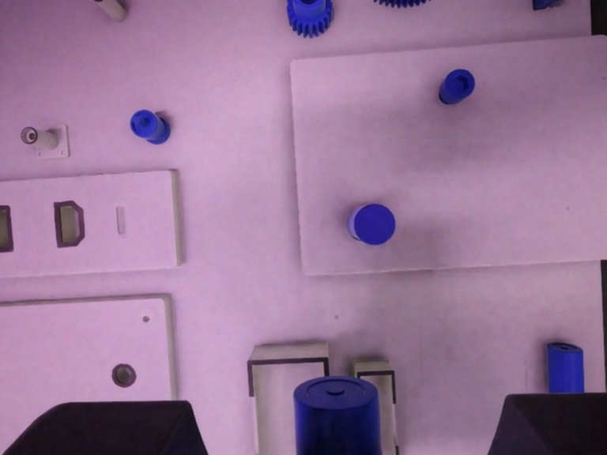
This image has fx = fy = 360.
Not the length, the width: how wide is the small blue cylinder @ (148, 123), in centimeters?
1.3 centimeters.
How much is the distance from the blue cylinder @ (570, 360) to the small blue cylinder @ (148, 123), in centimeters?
23.4 centimeters.
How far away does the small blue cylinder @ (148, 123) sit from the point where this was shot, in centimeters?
17.7 centimeters.
